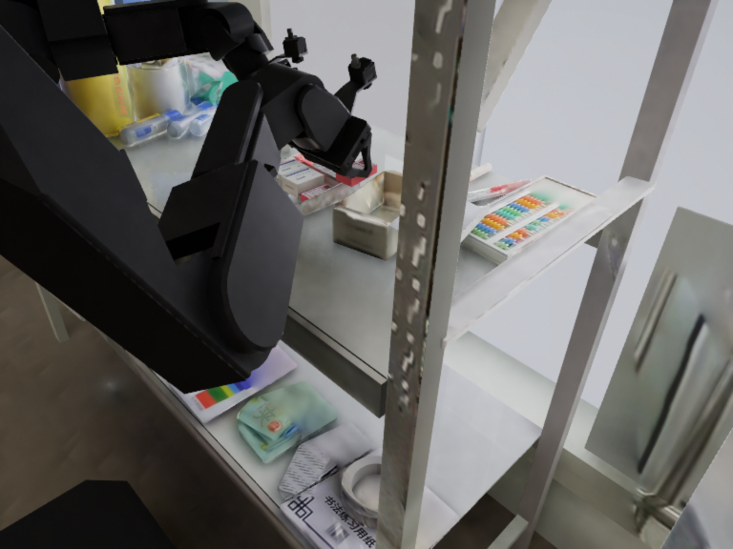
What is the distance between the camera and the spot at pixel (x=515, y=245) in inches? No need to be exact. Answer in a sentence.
I'd say 30 inches.
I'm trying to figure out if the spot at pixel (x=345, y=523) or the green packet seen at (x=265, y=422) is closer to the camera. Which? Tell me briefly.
Looks like the spot at pixel (x=345, y=523).
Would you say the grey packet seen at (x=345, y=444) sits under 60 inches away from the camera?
Yes.
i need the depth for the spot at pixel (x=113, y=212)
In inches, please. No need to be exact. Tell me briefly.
Close to 14 inches.
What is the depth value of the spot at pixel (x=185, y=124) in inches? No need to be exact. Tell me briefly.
About 42 inches from the camera.
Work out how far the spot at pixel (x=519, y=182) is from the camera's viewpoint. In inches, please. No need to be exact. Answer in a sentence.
It's 36 inches away.
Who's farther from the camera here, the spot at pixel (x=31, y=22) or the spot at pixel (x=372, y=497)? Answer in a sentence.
I'd go with the spot at pixel (x=372, y=497).
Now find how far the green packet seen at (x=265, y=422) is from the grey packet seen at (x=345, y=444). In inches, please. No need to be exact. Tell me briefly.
Straight line: 6 inches.
